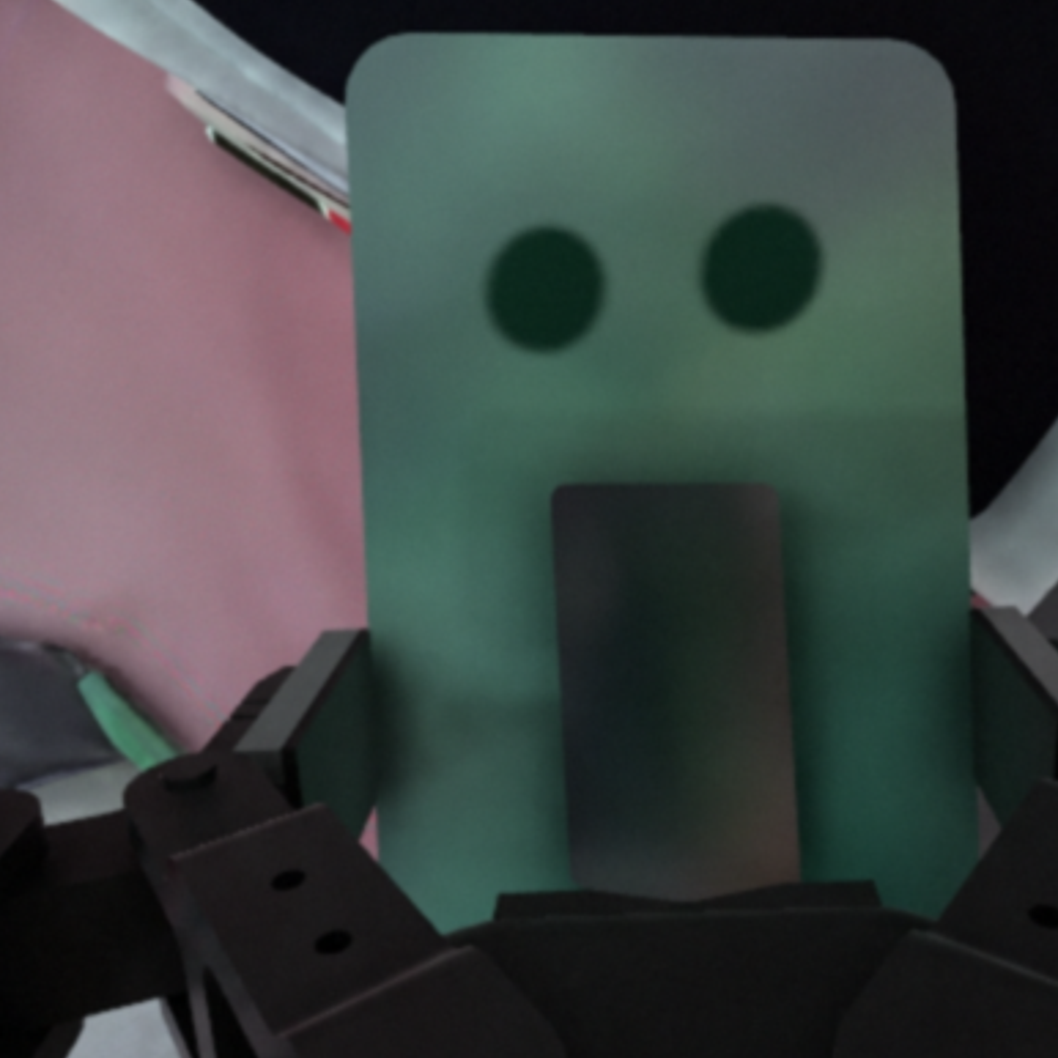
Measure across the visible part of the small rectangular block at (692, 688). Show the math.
True size ≈ 3.0 cm
Edges: (559, 696), (788, 683)
Apparent size = √((788 − 559)² + (696 − 683)²) = 229 px
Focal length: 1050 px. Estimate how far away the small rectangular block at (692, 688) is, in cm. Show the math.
Depth = focal length × true size ÷ apparent size = 1050 × 3.0 ÷ 229 = 13.8 cm
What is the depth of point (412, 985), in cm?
6.3
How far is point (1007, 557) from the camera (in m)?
0.230
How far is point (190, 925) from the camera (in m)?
0.080
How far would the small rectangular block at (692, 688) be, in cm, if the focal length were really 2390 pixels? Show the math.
Depth = focal length × true size ÷ apparent size = 2390 × 3.0 ÷ 229 = 31.3 cm
